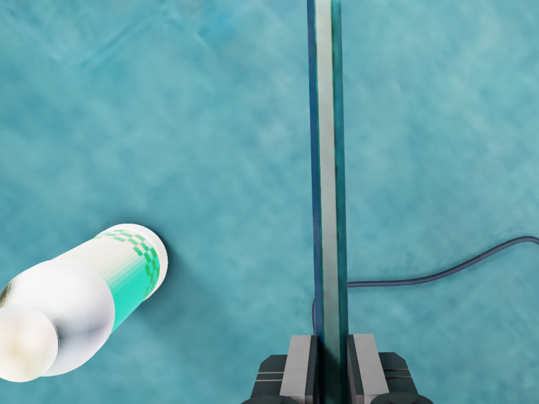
[INFO] the usb cable at <483, 255> offset from the fingertips along pointing direction: 15 centimeters
